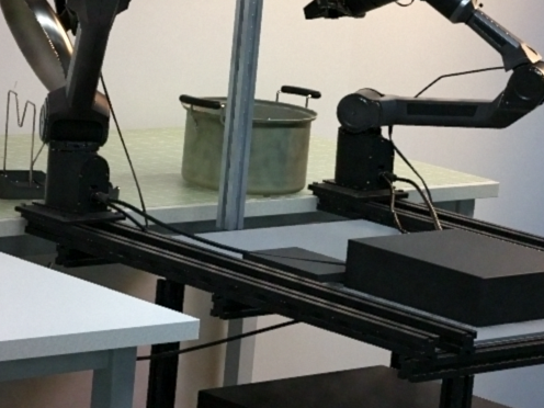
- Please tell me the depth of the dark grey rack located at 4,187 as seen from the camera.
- 4.16 m
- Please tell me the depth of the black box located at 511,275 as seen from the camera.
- 3.68 m
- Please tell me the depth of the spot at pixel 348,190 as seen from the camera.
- 4.42 m
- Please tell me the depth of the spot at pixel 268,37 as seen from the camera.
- 5.14 m
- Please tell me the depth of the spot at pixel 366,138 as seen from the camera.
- 4.40 m
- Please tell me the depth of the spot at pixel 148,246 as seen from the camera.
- 3.88 m
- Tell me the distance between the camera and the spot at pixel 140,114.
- 4.96 m
